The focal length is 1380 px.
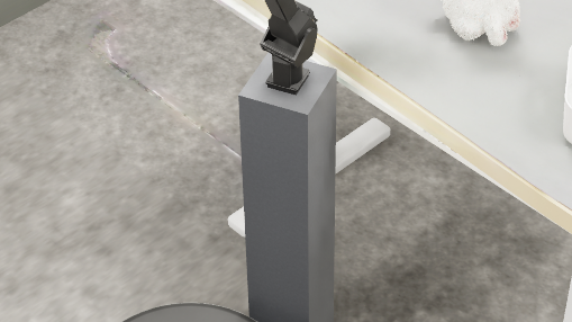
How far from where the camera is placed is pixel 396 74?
2584mm

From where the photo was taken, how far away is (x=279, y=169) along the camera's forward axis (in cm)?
264.1

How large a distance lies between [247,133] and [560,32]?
63.7 centimetres

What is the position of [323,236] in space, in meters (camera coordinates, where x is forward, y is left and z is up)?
(2.839, -0.076, -0.155)

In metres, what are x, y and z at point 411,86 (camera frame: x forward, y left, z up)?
(2.561, -0.234, 0.139)

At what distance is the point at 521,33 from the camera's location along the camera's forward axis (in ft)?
8.753

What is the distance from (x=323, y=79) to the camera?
2.581m

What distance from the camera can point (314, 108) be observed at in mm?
2536

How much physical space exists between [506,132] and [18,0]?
1.919 meters

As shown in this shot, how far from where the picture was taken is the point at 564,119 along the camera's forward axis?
7.950 ft

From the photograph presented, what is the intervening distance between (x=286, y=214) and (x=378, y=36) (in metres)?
0.392

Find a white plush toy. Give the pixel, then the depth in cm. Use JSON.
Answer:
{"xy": [470, 17], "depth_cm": 259.0}

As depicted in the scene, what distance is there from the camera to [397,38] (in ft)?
8.731

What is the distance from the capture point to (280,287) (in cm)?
288.2
